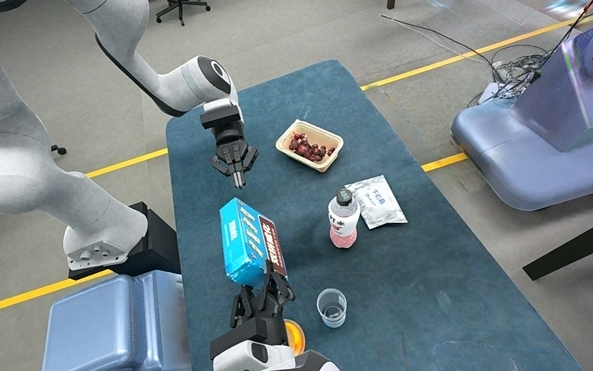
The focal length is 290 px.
> Depth estimate for the white packet at pixel x=379, y=209, please.
Approx. 73.4 cm
> Is it more than 200 cm from the camera to the dark red grapes at pixel x=314, y=150? Reply YES or NO.
NO
> how far is the table at pixel x=569, y=253 from the dark red grapes at pixel x=314, y=150 in real life
Approx. 105.5 cm
